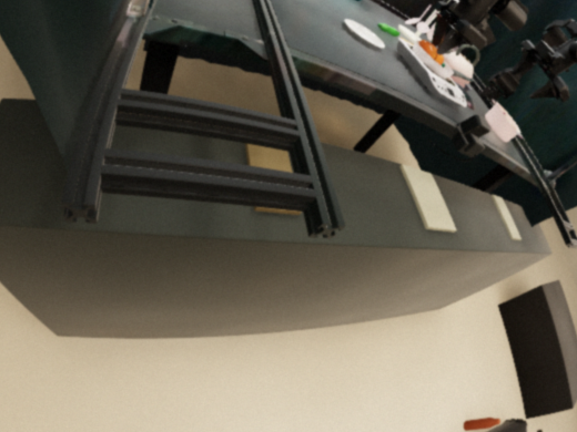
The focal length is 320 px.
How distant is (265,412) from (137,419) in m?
0.38

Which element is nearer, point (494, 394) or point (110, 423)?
point (110, 423)

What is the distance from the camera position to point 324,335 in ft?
3.42

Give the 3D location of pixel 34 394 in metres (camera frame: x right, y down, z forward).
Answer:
(-0.665, 0.456, 0.542)

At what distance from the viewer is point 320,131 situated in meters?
1.68

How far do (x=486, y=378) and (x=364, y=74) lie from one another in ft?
5.47

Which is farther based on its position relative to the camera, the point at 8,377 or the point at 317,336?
the point at 317,336

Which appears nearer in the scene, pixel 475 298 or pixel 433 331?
pixel 433 331

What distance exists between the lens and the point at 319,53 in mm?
411

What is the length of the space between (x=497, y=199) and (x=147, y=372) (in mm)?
1118

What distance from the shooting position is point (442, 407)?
1.09 metres

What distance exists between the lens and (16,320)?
611 millimetres

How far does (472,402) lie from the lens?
1174 millimetres

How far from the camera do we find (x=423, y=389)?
1098 mm

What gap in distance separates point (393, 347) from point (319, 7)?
1.18 metres

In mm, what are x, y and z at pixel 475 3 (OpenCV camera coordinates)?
(362, -421, 447)

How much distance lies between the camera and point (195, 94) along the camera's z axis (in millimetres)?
1393
